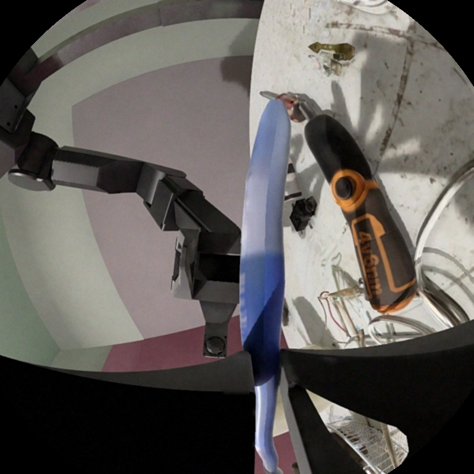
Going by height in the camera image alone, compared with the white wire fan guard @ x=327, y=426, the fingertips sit higher.
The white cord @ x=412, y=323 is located 9 centimeters from the end effector's fingertips.
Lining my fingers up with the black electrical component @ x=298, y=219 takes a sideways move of 8 centimeters right.
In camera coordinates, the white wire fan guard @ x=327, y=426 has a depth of 19 centimeters.
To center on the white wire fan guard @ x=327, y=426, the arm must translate right.
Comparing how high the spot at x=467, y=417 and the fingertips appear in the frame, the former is lower.
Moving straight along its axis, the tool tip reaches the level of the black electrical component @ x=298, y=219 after 20 centimeters.
